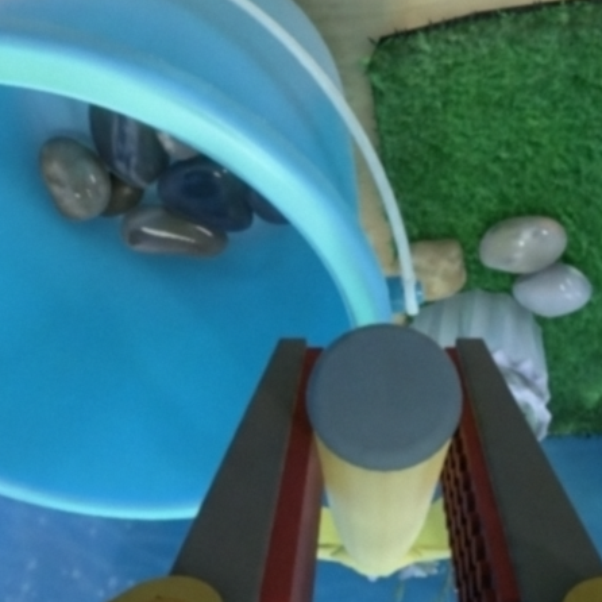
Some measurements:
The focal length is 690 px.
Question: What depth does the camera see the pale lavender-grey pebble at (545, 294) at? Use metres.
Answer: 0.402 m

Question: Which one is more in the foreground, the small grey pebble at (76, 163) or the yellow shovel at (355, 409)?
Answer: the yellow shovel

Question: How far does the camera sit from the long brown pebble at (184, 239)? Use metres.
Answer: 0.396 m

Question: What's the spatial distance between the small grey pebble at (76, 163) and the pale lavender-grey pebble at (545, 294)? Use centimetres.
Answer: 27.0 cm

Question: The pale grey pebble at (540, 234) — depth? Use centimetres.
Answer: 37.5 cm

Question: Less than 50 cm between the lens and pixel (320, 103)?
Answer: yes

